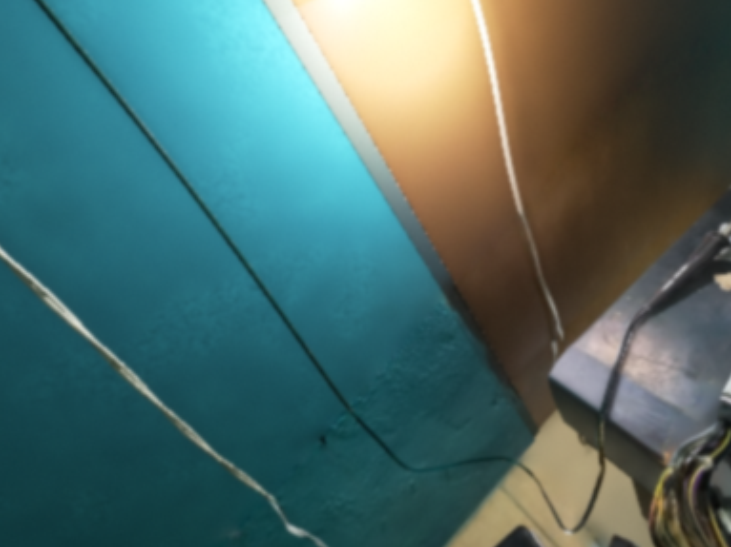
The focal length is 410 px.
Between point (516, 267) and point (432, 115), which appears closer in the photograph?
point (432, 115)

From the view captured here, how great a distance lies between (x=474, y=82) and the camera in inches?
17.47

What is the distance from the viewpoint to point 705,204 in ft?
2.528

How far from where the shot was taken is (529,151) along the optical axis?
0.509 metres

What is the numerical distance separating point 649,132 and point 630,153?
0.054 meters

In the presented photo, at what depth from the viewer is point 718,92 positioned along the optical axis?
652mm

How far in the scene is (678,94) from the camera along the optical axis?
603 millimetres

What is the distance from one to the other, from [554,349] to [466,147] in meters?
0.435

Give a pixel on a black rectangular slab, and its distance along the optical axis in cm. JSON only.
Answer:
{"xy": [527, 544], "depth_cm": 60.8}

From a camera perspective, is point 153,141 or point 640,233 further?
point 640,233

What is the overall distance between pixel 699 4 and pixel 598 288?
0.477 m

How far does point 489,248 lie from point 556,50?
259 millimetres

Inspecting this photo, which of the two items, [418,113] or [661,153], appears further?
[661,153]

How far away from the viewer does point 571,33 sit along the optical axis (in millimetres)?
474

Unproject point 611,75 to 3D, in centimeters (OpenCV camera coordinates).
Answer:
(35.7, -28.2, 52.6)

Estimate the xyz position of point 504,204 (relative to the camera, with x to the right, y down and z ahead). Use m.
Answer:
(0.197, -0.092, 0.522)

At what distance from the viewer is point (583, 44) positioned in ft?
1.599

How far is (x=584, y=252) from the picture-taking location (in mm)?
635
